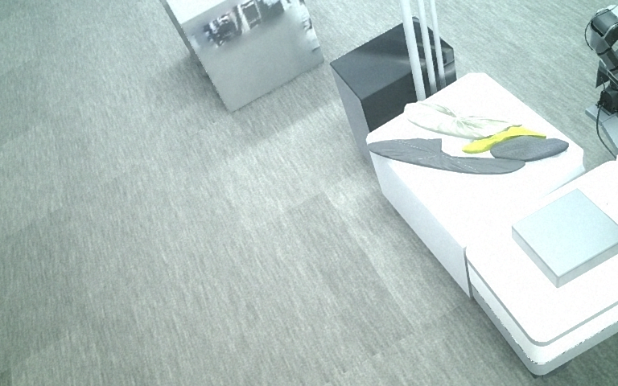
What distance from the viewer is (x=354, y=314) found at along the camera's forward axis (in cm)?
276.2

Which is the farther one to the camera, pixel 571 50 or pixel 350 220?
pixel 571 50

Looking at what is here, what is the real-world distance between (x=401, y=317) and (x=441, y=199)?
667mm

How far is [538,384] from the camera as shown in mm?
2343

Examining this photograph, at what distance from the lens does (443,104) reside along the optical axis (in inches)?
100.89

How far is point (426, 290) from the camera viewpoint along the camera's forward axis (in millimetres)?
2728

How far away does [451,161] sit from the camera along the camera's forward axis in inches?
94.28

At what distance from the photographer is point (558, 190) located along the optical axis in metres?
2.207

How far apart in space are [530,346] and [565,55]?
2.022m

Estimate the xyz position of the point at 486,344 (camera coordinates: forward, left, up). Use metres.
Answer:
(2.499, -0.779, -0.666)

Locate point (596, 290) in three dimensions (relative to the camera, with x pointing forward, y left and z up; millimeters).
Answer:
(1939, -980, -333)

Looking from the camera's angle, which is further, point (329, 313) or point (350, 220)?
point (350, 220)

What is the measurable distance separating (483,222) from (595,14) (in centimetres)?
82.8

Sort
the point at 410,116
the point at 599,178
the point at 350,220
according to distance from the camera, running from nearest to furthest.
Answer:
the point at 599,178
the point at 410,116
the point at 350,220

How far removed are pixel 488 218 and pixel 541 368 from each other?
1.976ft

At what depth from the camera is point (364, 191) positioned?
3180mm

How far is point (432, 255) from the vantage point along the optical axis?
282.8 cm
